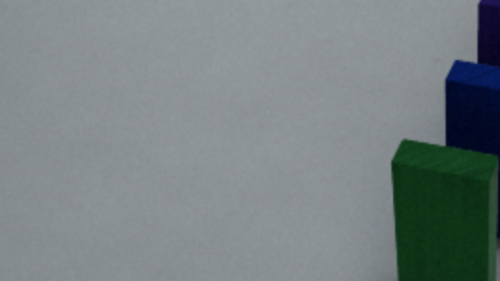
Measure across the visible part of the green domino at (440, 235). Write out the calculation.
Real size ≈ 2.0 cm
Edge pixels: (395, 235), (496, 235)
Size in the image = 496 - 395 = 101 px
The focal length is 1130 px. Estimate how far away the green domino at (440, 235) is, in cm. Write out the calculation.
Depth = focal length * real size / size in the image = 1130 * 2.0 / 101 = 22.4 cm
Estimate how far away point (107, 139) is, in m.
0.292
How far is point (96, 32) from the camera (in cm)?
33.0
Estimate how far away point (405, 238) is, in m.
0.224
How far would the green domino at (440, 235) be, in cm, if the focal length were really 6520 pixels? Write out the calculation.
Depth = focal length * real size / size in the image = 6520 * 2.0 / 101 = 129.1 cm
